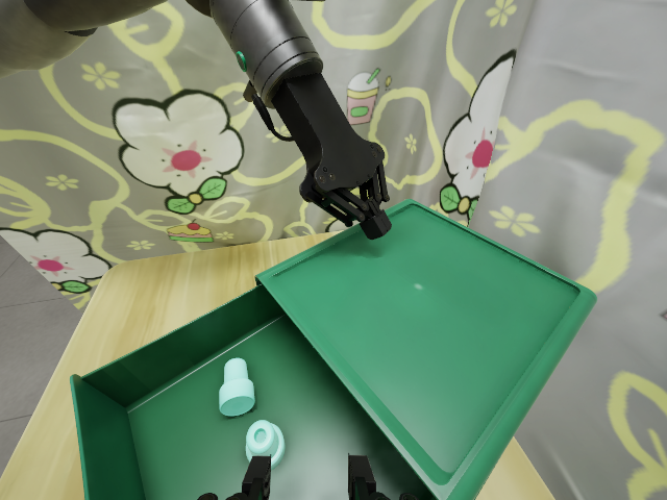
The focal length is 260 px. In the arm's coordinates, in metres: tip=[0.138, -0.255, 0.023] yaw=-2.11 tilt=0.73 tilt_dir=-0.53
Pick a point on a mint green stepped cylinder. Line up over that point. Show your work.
Mint green stepped cylinder: pixel (241, 399)
Spot straight below the gripper: (311, 491)
Gap right in the picture ≈ -0.053 m
Gap up in the picture ≈ 0.050 m
Picture right, in the arm's axes = (cos(yaw), sin(yaw)) = (cos(-2.11), sin(-2.11)) = (-0.513, -0.858)
Picture up, in the arm's axes = (-sin(yaw), cos(yaw)) = (0.858, -0.513)
Move = gap right × picture right + gap up × picture up = -0.053 × (-0.513, -0.858) + 0.050 × (0.858, -0.513) = (0.070, 0.020) m
Goal = tip + move = (0.138, -0.255) + (0.070, 0.020) = (0.208, -0.235) m
Distance to move = √(0.070² + 0.020²) = 0.073 m
Lined up already (within 0.02 m)? 0.073 ≥ 0.02, so no
